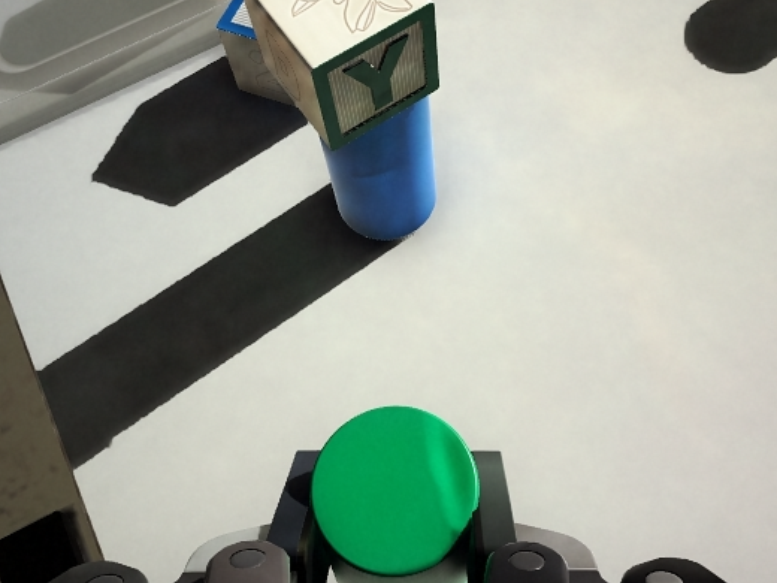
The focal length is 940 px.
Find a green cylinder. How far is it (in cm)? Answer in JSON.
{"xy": [377, 482], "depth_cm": 15.8}
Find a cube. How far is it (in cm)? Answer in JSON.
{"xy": [357, 27], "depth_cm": 19.1}
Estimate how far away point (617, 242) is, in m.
0.268
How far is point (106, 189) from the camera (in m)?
0.283
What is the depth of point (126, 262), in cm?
27.2
